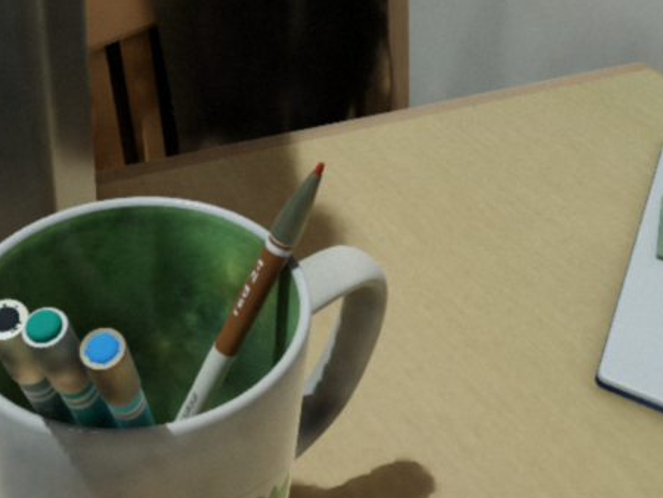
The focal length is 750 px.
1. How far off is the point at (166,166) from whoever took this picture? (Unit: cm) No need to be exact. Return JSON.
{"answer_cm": 50}
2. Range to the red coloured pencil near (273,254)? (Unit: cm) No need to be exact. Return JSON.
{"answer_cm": 19}
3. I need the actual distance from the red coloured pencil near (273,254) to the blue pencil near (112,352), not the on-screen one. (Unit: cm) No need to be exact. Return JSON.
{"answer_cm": 7}
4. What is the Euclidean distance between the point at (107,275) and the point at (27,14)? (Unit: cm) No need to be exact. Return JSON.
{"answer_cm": 11}
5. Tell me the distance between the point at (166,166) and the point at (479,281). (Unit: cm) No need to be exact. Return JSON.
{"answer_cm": 22}
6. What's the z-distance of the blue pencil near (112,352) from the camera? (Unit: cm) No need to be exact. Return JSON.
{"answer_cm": 12}
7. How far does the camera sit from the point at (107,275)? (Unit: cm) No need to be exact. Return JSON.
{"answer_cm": 22}
